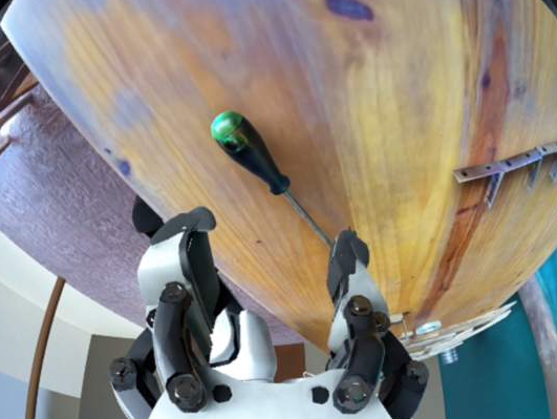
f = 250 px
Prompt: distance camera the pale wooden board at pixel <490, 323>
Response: Roughly 31.6 inches

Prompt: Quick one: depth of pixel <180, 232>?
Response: Roughly 3.4 inches

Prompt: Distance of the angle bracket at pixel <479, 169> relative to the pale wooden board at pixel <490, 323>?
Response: Roughly 45.5 inches

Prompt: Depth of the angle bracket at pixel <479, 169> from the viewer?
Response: Roughly 7.5 inches

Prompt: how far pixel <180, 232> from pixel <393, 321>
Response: Roughly 23.8 inches

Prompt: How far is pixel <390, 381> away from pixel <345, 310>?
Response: Roughly 1.2 inches

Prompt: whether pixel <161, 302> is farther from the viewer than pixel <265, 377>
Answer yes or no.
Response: No

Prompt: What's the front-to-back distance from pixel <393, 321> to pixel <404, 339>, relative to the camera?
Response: Roughly 6.4 inches

